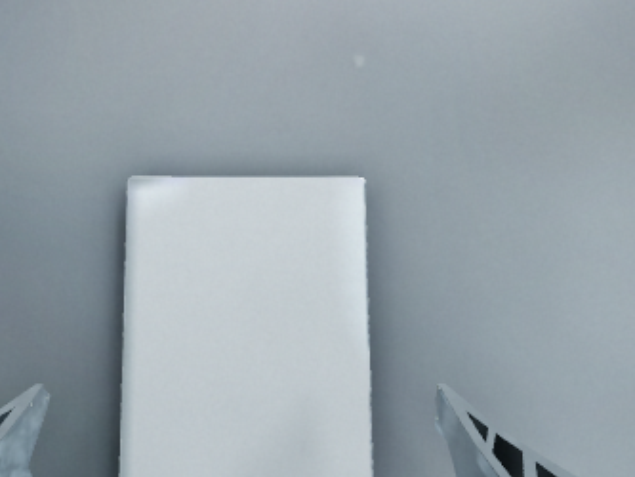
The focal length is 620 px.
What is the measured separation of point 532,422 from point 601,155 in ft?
0.277

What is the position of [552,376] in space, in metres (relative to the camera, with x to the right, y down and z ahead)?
(0.068, 0.041, 0.188)

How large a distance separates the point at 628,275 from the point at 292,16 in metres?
0.130

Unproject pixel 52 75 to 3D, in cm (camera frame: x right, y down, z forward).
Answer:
(-8.4, -5.1, 18.8)

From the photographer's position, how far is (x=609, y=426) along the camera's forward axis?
0.614 feet

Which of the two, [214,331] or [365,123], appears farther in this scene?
[365,123]

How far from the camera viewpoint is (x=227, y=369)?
6.67 inches

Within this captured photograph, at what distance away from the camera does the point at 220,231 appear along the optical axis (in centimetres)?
17.5

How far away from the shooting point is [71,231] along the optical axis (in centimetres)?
18.1

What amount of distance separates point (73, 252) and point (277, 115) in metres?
0.075

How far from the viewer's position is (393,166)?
0.194 metres

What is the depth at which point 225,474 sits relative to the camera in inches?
6.49

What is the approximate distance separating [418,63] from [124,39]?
93mm

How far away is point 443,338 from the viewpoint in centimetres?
18.7

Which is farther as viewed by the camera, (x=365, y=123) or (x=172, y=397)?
(x=365, y=123)

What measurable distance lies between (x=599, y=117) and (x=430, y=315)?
8.3 cm

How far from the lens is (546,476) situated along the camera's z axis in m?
0.103

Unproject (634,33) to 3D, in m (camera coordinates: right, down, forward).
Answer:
(0.100, -0.065, 0.208)

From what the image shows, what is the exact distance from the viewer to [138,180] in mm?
175
